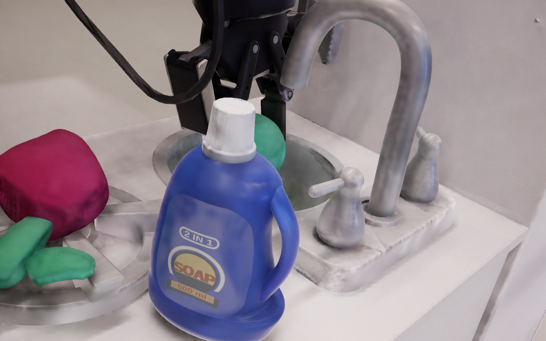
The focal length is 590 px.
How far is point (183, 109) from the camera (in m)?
0.41
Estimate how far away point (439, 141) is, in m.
0.43
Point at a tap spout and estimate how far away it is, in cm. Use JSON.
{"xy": [398, 126], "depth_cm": 37.7}
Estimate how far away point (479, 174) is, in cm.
48.9
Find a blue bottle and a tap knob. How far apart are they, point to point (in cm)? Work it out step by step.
Blue bottle: at (233, 279), depth ≈ 28.1 cm
Tap knob: at (416, 178), depth ≈ 43.3 cm
Gap in the image plane ≈ 13.3 cm
Depth gap = 43.3 - 28.1 = 15.2 cm
Straight-line distance = sqrt(gap in the image plane^2 + depth gap^2) = sqrt(13.3^2 + 15.2^2) = 20.2 cm
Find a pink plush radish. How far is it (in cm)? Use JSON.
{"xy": [62, 202], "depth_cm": 31.6}
